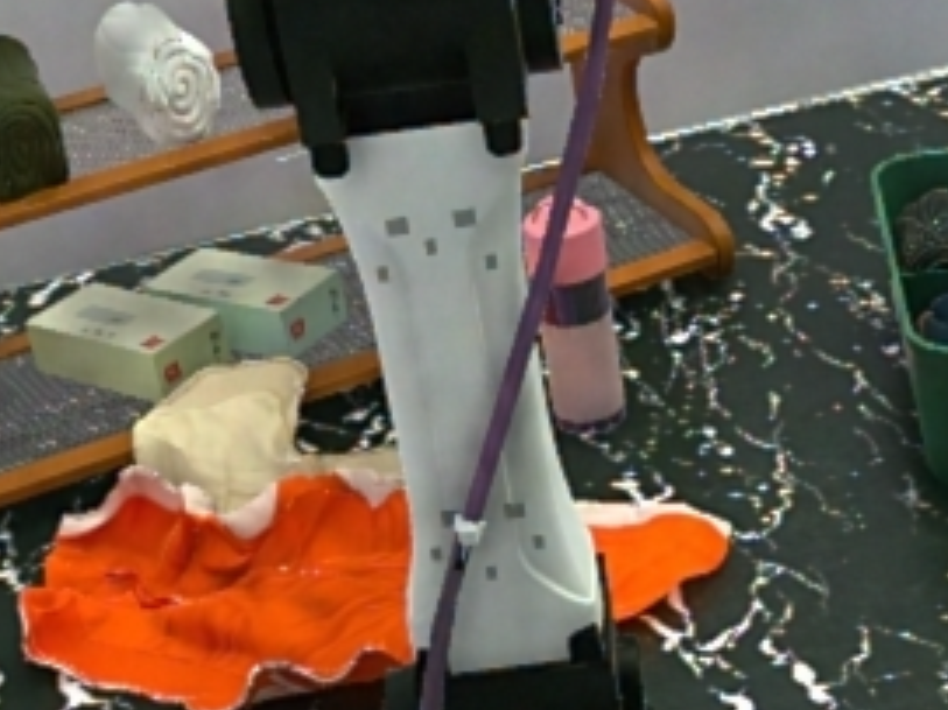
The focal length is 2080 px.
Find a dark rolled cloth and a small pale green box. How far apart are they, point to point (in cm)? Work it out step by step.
Dark rolled cloth: at (935, 239), depth ~ 111.4 cm
Small pale green box: at (274, 313), depth ~ 119.0 cm
Difference in the image plane ~ 36.8 cm
Depth difference = 119.0 - 111.4 = 7.6 cm
Total distance = sqrt(difference in the image plane**2 + depth difference**2) = sqrt(36.8**2 + 7.6**2) = 37.6 cm
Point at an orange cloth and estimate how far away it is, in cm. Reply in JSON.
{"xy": [134, 571], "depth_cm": 106.1}
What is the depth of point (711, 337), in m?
1.21
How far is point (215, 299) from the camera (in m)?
1.21
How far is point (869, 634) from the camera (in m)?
0.93
